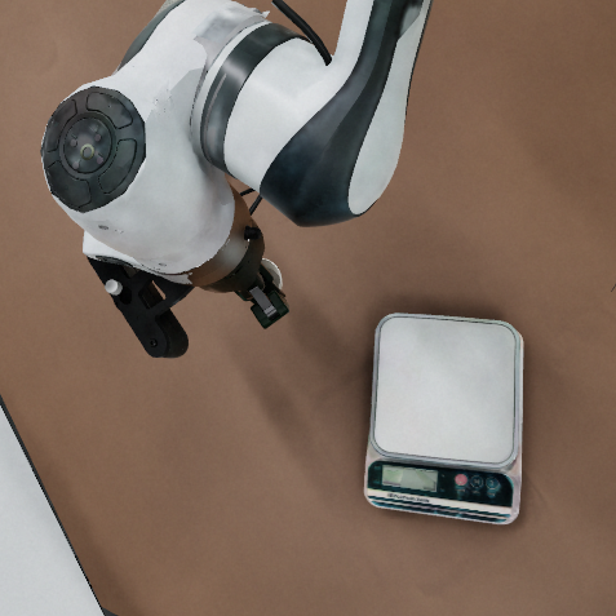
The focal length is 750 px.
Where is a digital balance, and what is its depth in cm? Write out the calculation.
Pixel: (430, 406)
Endpoints: (440, 516), (455, 316)
Apparent size = sqrt((455 - 440)^2 + (516 - 316)^2) = 201 px
Actual size: about 19.8 cm
Depth = focal length * actual size / apparent size = 750 * 19.8 / 201 = 73.9 cm
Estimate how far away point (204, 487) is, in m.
0.815
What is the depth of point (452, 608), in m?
0.737
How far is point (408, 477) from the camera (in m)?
0.752
